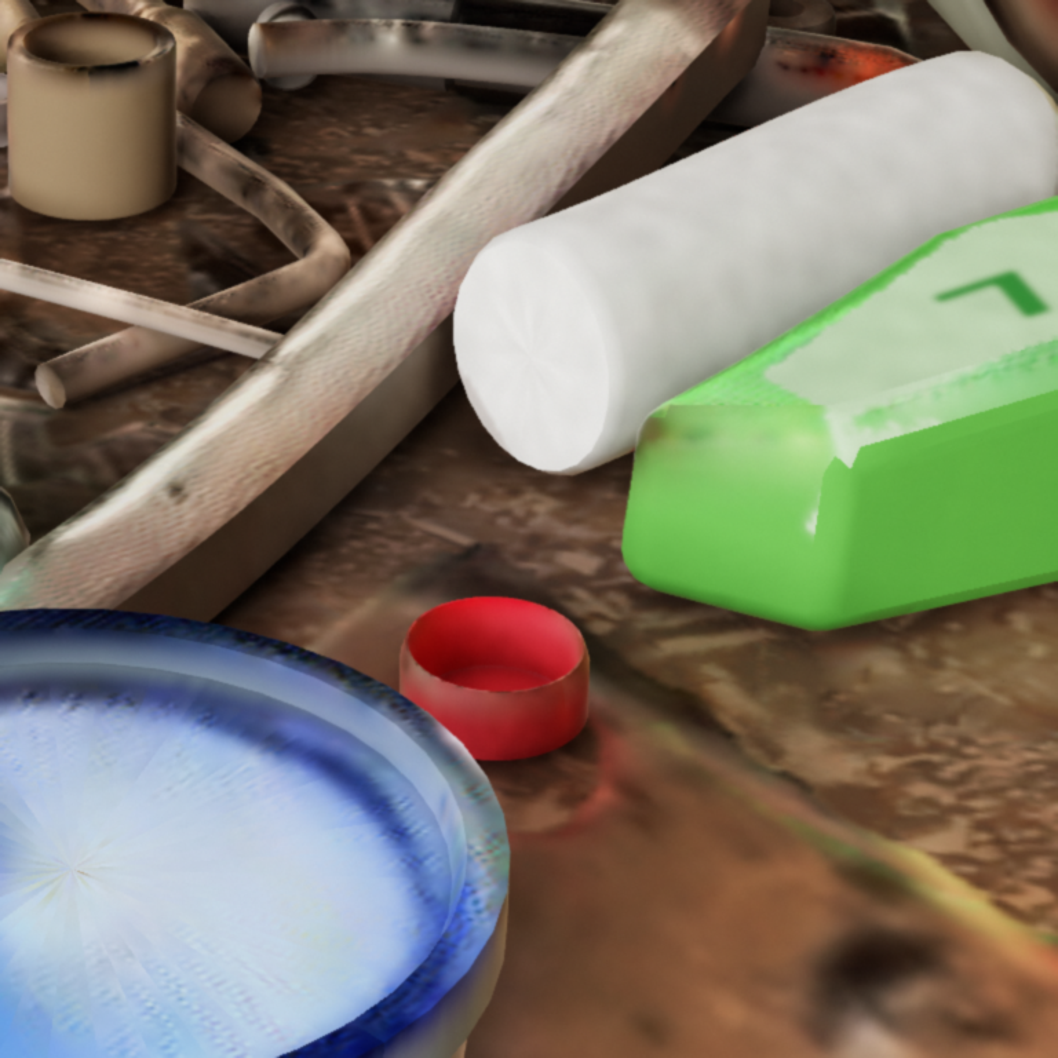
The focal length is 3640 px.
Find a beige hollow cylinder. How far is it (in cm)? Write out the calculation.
Location: (69, 156)
Edge pixels: (91, 11), (91, 220)
Span in pixels = 220 - 11 = 209 px
Actual span ≈ 5.1 cm
Distance from the camera = focal length × actual span / span in pixels = 3640 × 5.1 / 209 = 88.8 cm
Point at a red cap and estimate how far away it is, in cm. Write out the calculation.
Location: (511, 683)
Edge pixels: (399, 678), (589, 678)
Span in pixels = 589 - 399 = 190 px
Actual span ≈ 3.5 cm
Distance from the camera = focal length × actual span / span in pixels = 3640 × 3.5 / 190 = 67.1 cm
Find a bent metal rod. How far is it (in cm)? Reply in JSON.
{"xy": [281, 296], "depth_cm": 79.7}
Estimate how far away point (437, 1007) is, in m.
0.484
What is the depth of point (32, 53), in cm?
84.8
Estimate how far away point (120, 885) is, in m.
0.512
